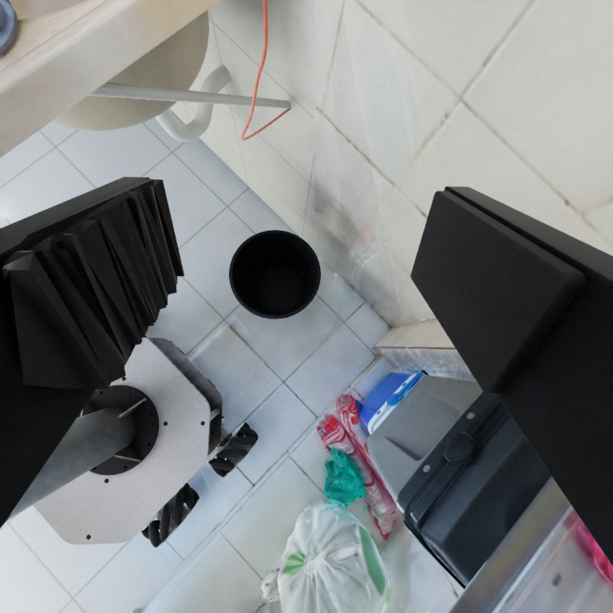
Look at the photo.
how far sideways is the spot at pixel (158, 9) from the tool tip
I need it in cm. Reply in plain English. Centering the tool tip on the spot at pixel (158, 9) calls for a sideways translation of 15.4 centimeters to the left.
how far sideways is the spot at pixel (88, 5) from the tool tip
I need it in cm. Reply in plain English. Centering the tool tip on the spot at pixel (88, 5) calls for a sideways translation of 22.5 centimeters to the left.
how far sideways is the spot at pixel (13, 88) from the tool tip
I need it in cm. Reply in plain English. Centering the tool tip on the spot at pixel (13, 88) calls for a sideways translation of 28.0 centimeters to the left.
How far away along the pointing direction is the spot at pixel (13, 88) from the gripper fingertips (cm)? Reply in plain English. To be level with the spot at pixel (13, 88), the gripper must still advance 27.8 centimeters.
